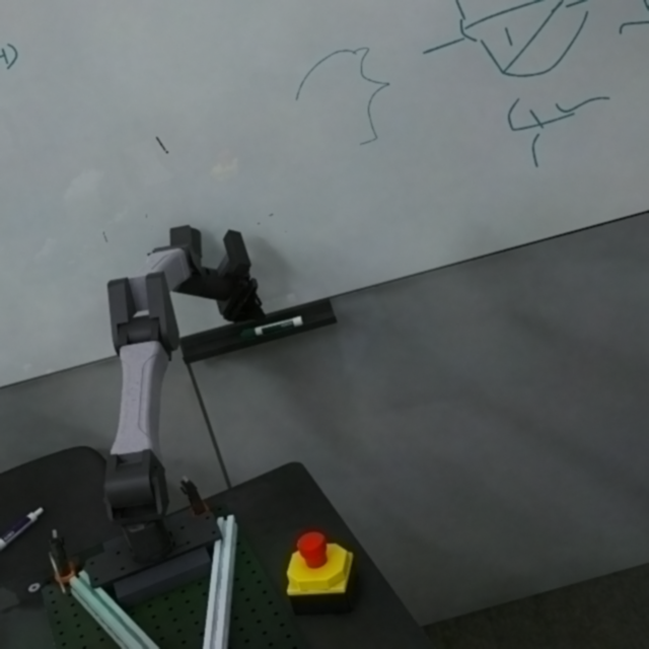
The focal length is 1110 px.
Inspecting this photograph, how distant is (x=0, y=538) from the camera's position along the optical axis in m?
1.985

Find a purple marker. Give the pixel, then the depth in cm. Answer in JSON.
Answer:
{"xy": [33, 516], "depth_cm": 202.9}

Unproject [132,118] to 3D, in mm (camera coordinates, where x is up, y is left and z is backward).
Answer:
(371, 346, -2005)

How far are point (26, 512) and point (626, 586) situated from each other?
140.0cm

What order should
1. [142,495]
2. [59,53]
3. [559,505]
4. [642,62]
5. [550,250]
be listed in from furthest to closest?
[559,505] > [550,250] > [642,62] > [59,53] > [142,495]

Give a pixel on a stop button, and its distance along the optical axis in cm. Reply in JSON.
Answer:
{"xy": [314, 563], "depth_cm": 147.5}

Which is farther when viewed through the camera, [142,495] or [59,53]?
[59,53]

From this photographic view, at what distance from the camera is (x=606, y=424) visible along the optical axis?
97.09 inches

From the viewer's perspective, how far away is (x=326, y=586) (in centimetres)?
146.3

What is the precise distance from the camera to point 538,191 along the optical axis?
7.180ft

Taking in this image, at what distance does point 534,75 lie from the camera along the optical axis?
2081 millimetres

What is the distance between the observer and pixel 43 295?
6.994 ft

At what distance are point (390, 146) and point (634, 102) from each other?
1.568 ft

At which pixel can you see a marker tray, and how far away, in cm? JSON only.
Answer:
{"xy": [312, 315], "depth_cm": 220.8}

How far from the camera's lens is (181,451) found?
2.334 meters

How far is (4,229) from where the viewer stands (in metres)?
2.062

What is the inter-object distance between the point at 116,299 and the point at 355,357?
0.682 m

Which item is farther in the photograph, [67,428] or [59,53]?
[67,428]

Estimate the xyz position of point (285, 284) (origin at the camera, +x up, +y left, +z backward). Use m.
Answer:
(0.079, 0.077, -2.197)

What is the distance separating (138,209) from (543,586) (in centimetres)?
133.4
